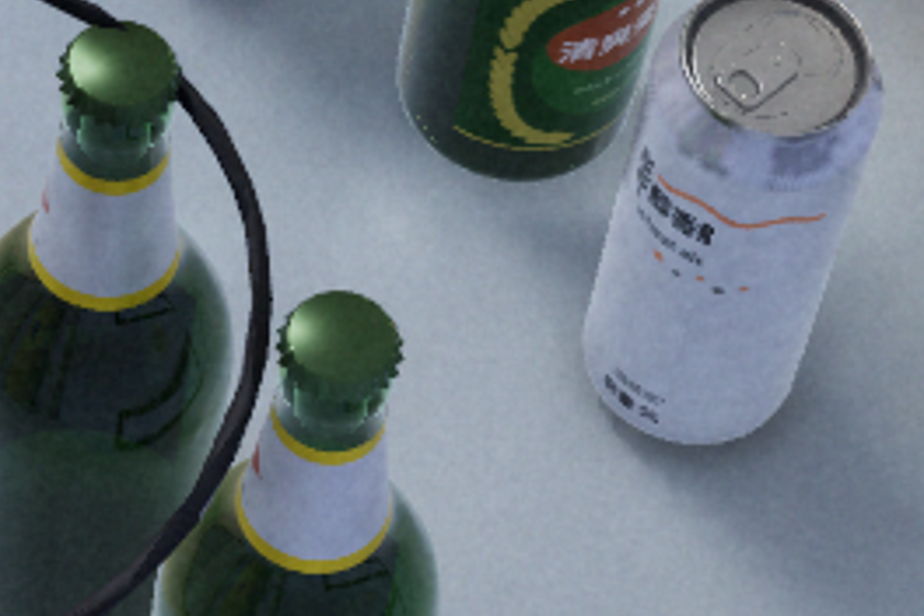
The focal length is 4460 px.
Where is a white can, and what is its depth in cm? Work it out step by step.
Position in the image: (778, 145)
Endpoints: (623, 173), (839, 245)
Span in the image = √((839 - 623)² + (245 - 173)²) = 228 px
Actual span ≈ 6.5 cm
Distance from the camera = focal length · actual span / span in the image = 4460 · 6.5 / 228 = 127.1 cm
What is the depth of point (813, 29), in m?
1.248
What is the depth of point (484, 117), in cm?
137.0
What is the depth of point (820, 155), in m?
1.233
